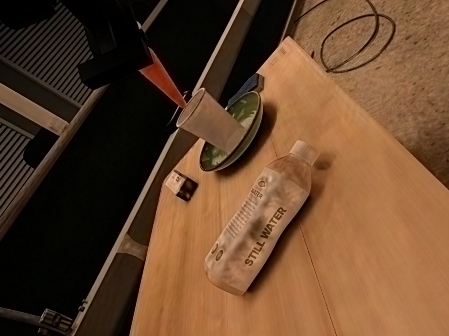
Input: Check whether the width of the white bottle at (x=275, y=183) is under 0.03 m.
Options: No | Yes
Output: No
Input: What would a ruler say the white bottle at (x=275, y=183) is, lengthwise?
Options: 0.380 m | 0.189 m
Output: 0.189 m
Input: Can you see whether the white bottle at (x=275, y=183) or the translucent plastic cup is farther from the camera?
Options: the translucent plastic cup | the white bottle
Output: the translucent plastic cup
